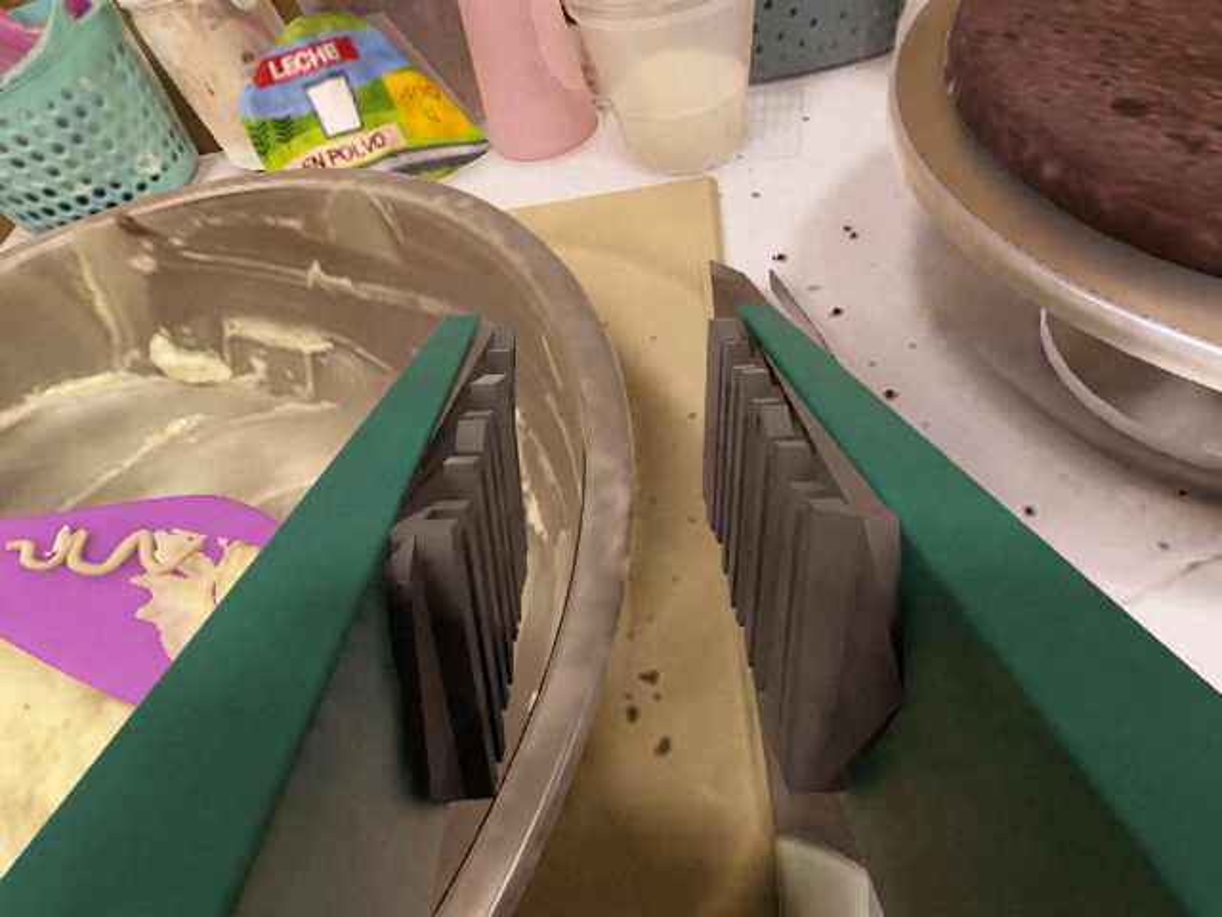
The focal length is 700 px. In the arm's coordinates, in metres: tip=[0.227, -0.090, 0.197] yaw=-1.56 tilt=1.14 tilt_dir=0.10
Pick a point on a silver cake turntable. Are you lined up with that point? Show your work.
Silver cake turntable: pixel (1096, 316)
Where the gripper would land, going straight down: (725, 779)
Error right in the image ≈ 0.111 m
Error up in the image ≈ 0.073 m
Image right, in the arm's axes = (cos(yaw), sin(yaw)) = (cos(-1.56), sin(-1.56)) = (0.011, -1.000)
Image up, in the arm's axes = (-sin(yaw), cos(yaw)) = (1.000, 0.011)
Move = error right · image right + error up · image up = 0.111 · (0.011, -1.000) + 0.073 · (1.000, 0.011) = (0.074, -0.110) m
Goal = tip + move = (0.227, -0.090) + (0.074, -0.110) = (0.301, -0.200) m
Distance to move = √(0.074² + (-0.110)²) = 0.133 m
Lined up (within 0.02 m)? 0.133 ≥ 0.02, so no
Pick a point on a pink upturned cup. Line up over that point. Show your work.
Pink upturned cup: pixel (503, 33)
Where the gripper would land, going straight down: (725, 779)
Error right in the image ≈ -0.070 m
Error up in the image ≈ 0.423 m
Image right, in the arm's axes = (cos(yaw), sin(yaw)) = (cos(-1.56), sin(-1.56)) = (0.011, -1.000)
Image up, in the arm's axes = (-sin(yaw), cos(yaw)) = (1.000, 0.011)
Move = error right · image right + error up · image up = -0.070 · (0.011, -1.000) + 0.423 · (1.000, 0.011) = (0.422, 0.075) m
Goal = tip + move = (0.227, -0.090) + (0.422, 0.075) = (0.649, -0.015) m
Distance to move = √(0.422² + 0.075²) = 0.429 m
Lined up already (within 0.02 m)? 0.429 ≥ 0.02, so no
